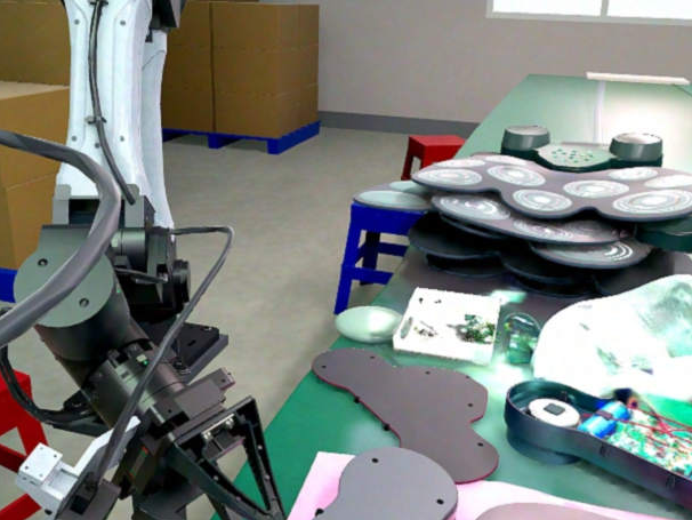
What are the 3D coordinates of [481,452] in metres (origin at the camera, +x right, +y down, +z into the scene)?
(0.123, 0.175, 0.647)

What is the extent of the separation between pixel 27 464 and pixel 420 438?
36.9cm

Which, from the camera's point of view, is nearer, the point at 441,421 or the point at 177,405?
the point at 177,405

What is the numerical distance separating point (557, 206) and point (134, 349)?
2.187 ft

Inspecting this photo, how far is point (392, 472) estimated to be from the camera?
0.539 m

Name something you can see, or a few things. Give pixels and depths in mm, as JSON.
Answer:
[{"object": "pale rounded disc", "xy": [384, 326], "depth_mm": 865}, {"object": "screws", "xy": [476, 333], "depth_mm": 877}]

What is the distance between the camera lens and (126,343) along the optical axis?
0.480 metres

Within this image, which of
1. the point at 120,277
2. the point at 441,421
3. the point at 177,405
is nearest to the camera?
the point at 177,405

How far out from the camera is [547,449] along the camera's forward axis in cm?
63.5

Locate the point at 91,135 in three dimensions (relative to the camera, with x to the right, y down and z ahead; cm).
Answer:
(-18.7, -9.2, 52.1)

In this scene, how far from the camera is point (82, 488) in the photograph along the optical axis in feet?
1.305

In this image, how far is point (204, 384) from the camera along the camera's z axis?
1.499 ft

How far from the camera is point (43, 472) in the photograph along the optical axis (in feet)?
1.300

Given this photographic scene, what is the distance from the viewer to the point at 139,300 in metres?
0.532

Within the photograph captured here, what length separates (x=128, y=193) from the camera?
0.512 metres

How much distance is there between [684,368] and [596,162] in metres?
0.538

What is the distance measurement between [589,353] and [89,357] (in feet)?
1.751
